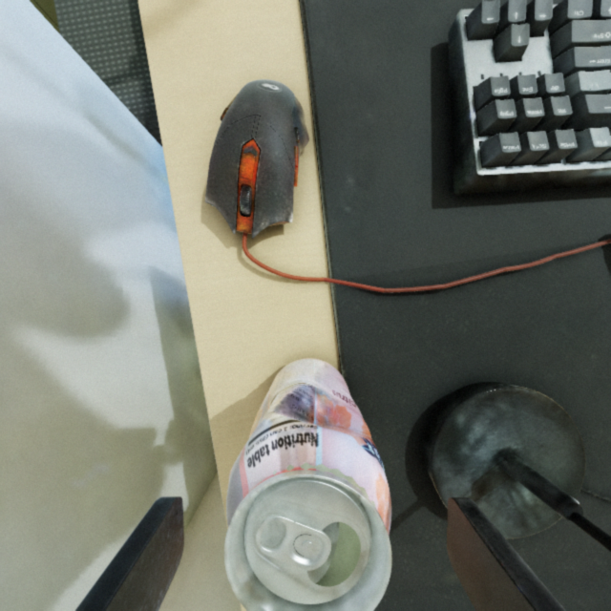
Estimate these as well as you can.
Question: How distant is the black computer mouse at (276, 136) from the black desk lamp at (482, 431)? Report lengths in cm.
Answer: The black computer mouse at (276, 136) lies at a distance from the black desk lamp at (482, 431) of about 26.8 cm.

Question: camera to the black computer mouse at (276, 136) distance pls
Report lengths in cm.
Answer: The estimated depth of the black computer mouse at (276, 136) from the camera is 15.0 cm.

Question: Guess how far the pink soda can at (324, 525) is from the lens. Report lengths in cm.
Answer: The range from the camera to the pink soda can at (324, 525) is 7.1 cm.

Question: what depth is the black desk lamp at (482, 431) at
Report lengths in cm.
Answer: The distance between the lens and the black desk lamp at (482, 431) is 16.4 cm.

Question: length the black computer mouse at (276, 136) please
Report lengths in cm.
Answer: Lengthwise, the black computer mouse at (276, 136) comes in at around 11.3 cm.

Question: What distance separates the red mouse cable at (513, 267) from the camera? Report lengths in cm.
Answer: The red mouse cable at (513, 267) has a depth from the camera of 17.4 cm.

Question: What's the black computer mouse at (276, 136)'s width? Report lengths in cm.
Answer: Measured across, the black computer mouse at (276, 136) comes to 6.3 cm.

